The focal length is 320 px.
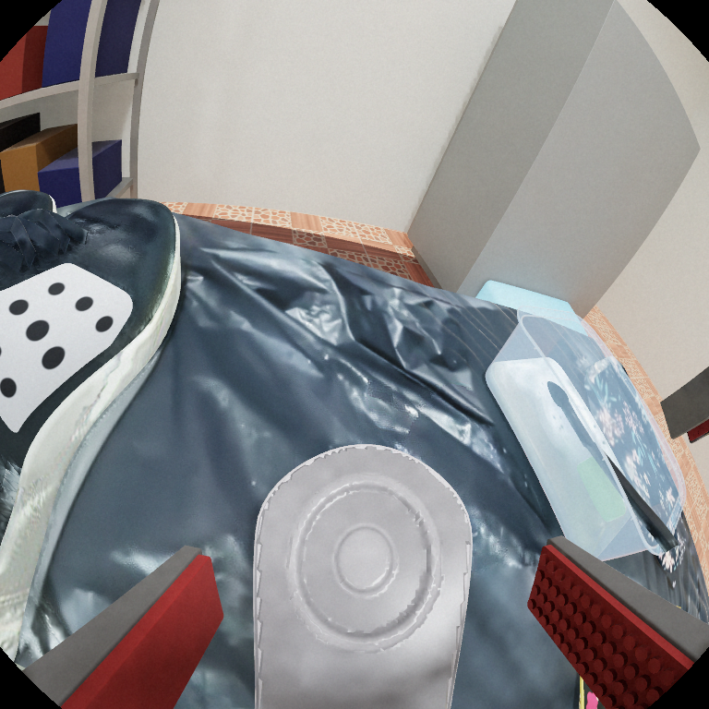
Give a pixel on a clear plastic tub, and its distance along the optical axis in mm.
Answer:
(551, 378), 168 mm

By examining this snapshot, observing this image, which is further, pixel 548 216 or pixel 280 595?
pixel 548 216

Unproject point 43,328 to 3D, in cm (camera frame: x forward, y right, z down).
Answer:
(7.8, -11.7, -1.0)

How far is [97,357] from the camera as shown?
0.357 feet

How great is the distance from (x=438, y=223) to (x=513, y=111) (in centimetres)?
50.0

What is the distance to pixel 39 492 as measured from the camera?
0.240ft

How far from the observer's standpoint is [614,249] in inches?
37.91

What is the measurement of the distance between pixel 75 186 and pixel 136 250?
0.90 metres

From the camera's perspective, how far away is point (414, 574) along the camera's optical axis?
0.07m

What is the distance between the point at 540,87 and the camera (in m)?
0.56

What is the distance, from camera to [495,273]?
952 millimetres

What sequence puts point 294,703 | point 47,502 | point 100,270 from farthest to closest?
1. point 100,270
2. point 47,502
3. point 294,703

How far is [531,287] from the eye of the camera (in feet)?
3.43

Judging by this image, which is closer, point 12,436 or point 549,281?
point 12,436

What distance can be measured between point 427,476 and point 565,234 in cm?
113.2

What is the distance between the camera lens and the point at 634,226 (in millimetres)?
874

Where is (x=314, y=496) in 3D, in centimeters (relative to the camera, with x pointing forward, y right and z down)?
(8.9, -1.2, 4.3)

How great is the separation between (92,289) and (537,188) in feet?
3.24
